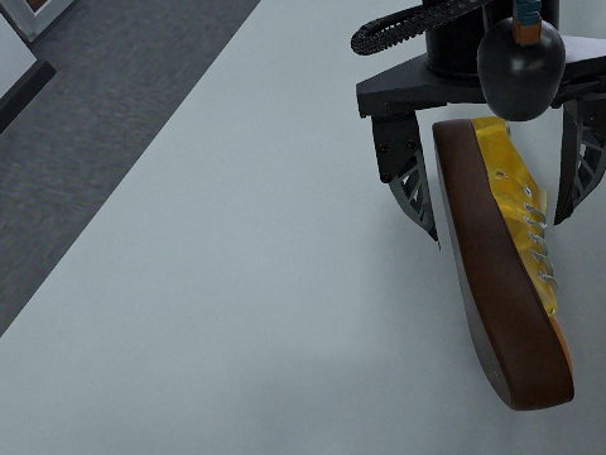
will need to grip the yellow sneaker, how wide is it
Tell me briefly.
About 6.0 centimetres.
